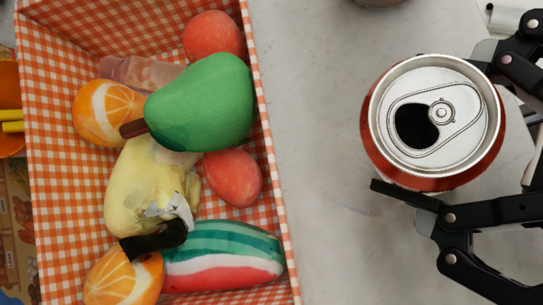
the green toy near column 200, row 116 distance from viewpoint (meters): 0.30
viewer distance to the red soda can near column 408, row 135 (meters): 0.29
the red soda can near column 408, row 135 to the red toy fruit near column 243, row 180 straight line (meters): 0.12
